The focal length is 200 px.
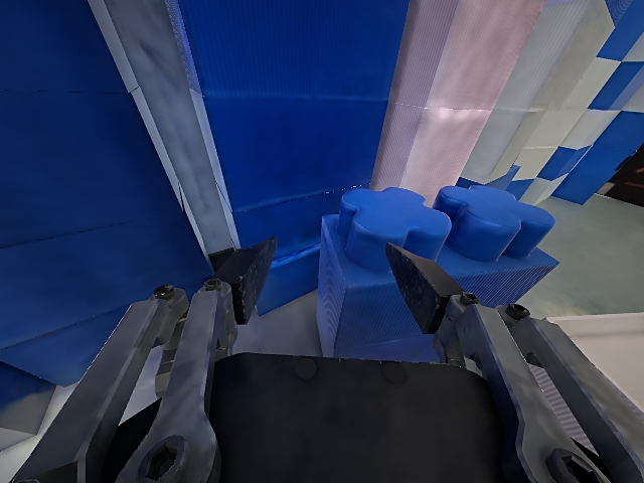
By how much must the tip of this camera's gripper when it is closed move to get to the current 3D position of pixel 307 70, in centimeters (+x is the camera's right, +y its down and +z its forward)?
(-2.6, -22.4, 12.7)

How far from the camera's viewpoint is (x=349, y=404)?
0.038 metres

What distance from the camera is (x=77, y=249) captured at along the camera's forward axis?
27.0cm

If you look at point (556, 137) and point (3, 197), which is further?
point (556, 137)

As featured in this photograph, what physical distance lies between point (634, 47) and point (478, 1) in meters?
1.171

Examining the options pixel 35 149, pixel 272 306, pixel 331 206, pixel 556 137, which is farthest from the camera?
pixel 556 137

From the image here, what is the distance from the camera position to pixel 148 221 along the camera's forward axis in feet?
0.975

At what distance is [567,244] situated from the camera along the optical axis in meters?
0.846

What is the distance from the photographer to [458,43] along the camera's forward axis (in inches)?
10.62

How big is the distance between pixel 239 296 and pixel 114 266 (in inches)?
14.56

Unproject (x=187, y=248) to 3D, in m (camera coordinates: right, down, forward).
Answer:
(-0.238, 0.012, 0.351)

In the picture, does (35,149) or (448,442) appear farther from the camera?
(35,149)

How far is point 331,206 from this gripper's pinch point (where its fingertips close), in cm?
30.0

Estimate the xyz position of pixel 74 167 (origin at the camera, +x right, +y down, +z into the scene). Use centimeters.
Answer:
(-28.5, -8.5, 22.9)

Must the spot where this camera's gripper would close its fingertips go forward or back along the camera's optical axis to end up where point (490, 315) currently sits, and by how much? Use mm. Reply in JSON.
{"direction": "back", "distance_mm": 81}

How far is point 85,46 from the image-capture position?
0.623 ft

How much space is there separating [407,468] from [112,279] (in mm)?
446

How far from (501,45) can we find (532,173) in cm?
107.6

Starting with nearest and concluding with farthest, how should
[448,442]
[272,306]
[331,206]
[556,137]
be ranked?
[448,442], [331,206], [272,306], [556,137]

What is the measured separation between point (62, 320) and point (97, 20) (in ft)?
1.309

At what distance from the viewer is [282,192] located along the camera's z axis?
1.121ft

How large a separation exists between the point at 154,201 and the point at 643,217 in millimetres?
2147

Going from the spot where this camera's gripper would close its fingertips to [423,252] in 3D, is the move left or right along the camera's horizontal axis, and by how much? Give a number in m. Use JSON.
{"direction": "right", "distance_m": 0.107}

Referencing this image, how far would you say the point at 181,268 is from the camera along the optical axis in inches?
14.40

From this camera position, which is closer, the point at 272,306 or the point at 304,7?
the point at 304,7

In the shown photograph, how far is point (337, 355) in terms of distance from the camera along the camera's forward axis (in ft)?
1.079

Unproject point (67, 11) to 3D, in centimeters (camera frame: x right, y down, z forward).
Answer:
(-22.5, -20.4, 17.6)
